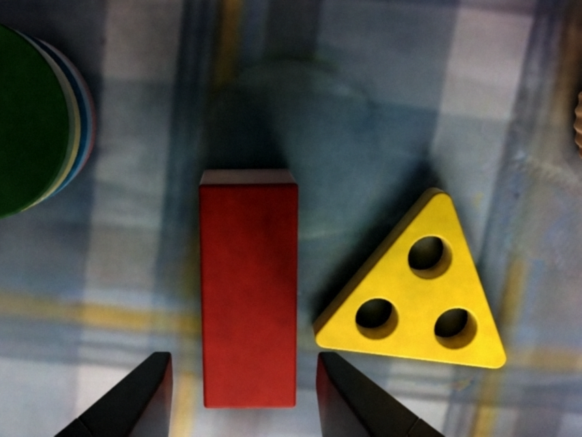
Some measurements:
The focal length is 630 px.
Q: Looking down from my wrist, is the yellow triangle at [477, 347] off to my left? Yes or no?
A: No.
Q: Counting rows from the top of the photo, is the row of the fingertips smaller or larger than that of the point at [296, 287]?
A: Larger.
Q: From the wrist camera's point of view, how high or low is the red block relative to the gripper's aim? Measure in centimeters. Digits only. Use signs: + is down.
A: -1.9
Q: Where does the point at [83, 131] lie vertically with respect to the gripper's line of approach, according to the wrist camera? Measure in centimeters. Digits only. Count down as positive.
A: -4.5
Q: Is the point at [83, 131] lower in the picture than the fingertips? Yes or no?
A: No.
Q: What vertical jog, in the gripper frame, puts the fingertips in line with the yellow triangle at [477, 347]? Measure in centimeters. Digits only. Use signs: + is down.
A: +1.6
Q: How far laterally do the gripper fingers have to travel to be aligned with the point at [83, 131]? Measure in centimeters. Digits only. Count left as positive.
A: +4.0
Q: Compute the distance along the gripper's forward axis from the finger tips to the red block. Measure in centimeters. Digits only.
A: 1.6
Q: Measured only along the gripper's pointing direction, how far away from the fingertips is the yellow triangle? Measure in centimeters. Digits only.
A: 2.5
